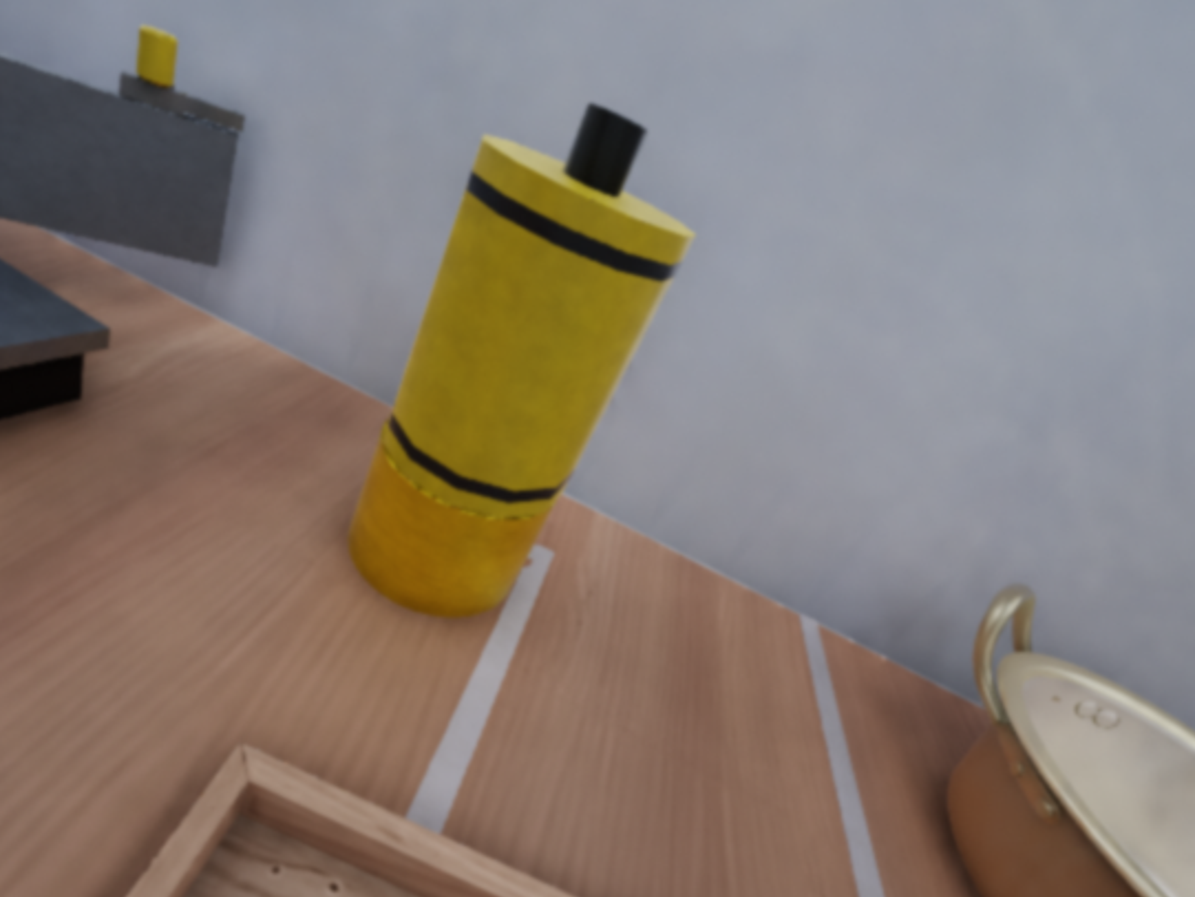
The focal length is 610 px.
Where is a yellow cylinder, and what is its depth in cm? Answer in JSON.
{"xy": [487, 445], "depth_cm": 21.4}
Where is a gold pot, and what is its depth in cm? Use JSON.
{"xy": [1169, 882], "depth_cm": 28.4}
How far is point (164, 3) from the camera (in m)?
0.32
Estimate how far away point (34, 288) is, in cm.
26.3
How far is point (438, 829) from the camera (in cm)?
18.6
